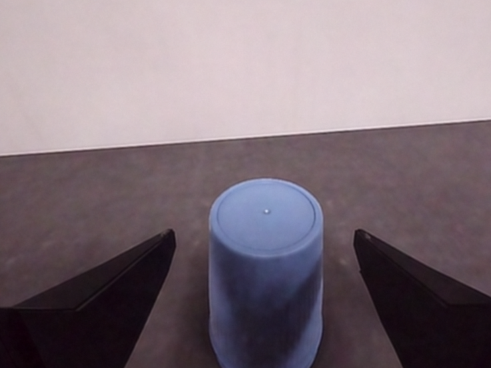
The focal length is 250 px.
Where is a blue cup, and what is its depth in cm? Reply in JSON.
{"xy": [262, 345], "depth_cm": 13.8}
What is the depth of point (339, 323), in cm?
20.8
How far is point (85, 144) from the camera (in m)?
0.428
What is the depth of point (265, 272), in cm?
11.0
